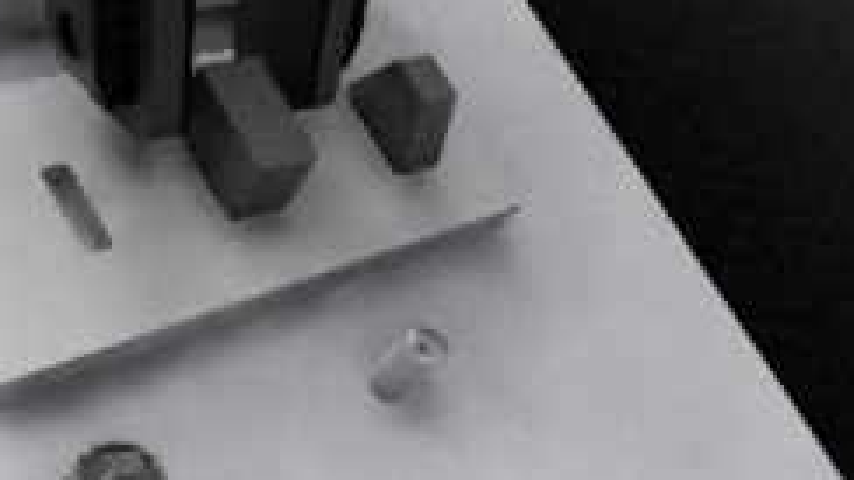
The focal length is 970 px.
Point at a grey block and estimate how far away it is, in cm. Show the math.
Pixel: (246, 166)
Opposite edges: (199, 64), (285, 206)
Apparent size = sqrt((285 - 199)**2 + (206 - 64)**2) = 166 px
Physical size ~ 2.7 cm
Distance = focal length * physical size / apparent size = 970 * 2.7 / 166 = 15.8 cm
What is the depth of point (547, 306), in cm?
20.8
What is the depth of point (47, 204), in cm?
15.0
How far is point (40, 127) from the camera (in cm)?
15.5
